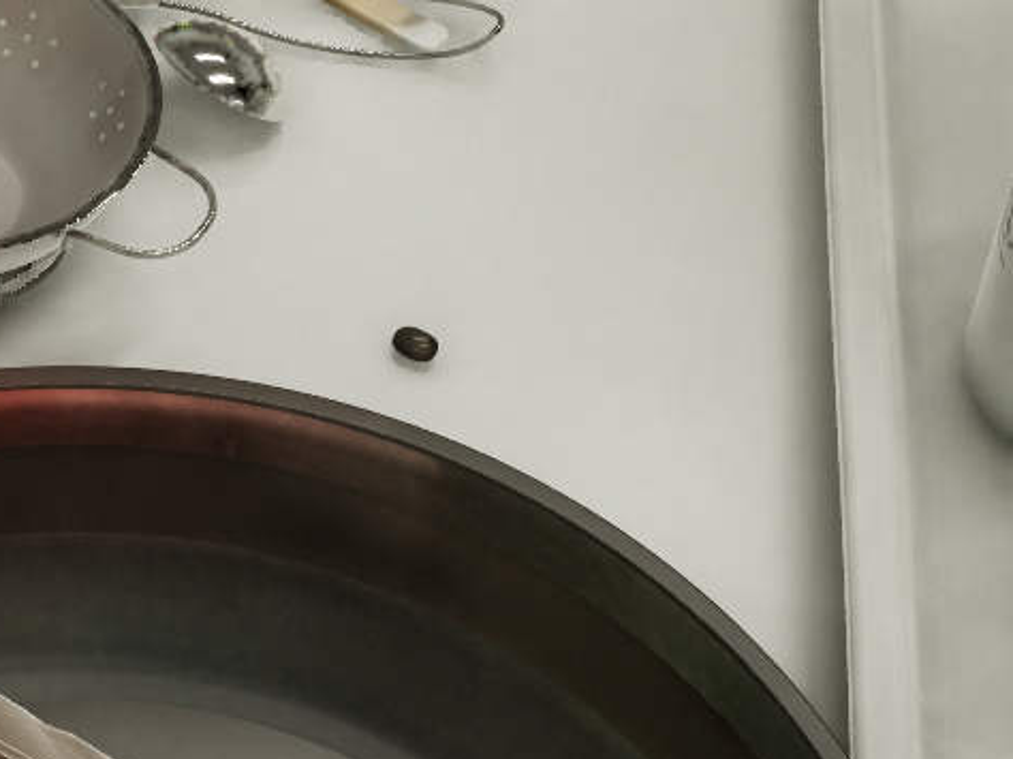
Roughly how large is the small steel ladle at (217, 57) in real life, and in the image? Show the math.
True span ≈ 3.4 cm
Edges: (166, 23), (288, 104)
Apparent span = √((288 − 166)² + (104 − 23)²) = 146 px
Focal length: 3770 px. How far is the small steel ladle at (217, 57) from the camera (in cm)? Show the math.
Distance from the camera = focal length × true span ÷ apparent span = 3770 × 3.4 ÷ 146 = 87.8 cm
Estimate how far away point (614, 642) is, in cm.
74.6
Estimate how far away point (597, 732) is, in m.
0.752
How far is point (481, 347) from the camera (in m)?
0.848
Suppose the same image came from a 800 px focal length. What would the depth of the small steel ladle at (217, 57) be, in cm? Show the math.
Distance from the camera = focal length × true span ÷ apparent span = 800 × 3.4 ÷ 146 = 18.6 cm
